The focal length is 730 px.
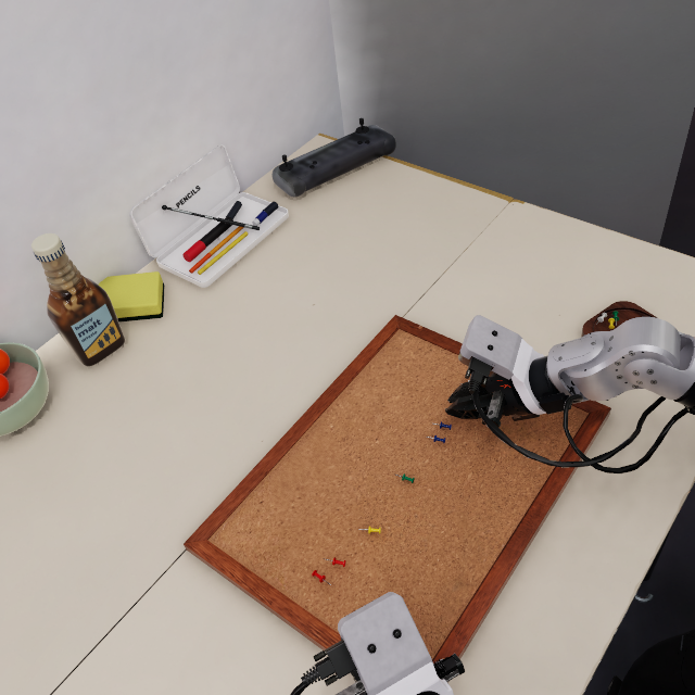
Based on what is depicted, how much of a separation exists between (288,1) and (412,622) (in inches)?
38.59

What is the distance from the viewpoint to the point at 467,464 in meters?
0.802

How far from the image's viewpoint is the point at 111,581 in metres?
0.767

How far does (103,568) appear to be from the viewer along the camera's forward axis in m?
0.778

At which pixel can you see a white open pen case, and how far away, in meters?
(213, 191), 1.167 meters

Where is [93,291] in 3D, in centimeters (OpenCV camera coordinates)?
(-32.2, -7.1, 92.3)

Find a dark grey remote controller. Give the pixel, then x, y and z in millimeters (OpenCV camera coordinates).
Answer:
[381, 144], at (58, -341, 1224)

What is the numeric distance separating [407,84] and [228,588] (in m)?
0.962

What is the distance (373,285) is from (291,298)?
0.385 feet

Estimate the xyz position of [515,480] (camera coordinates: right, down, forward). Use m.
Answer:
(0.180, 0.143, 0.782)

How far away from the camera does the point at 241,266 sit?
3.584ft

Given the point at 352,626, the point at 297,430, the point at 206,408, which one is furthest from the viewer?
the point at 206,408

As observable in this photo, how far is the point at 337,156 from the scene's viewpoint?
1198 mm

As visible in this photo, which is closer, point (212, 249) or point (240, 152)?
point (212, 249)

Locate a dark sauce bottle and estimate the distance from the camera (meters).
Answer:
(77,303), 0.910 meters

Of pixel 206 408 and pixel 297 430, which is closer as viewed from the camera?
pixel 297 430

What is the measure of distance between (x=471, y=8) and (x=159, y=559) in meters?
1.016

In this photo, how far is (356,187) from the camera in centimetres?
119.9

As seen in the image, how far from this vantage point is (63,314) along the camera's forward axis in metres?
0.907

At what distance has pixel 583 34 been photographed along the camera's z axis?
1.280 metres
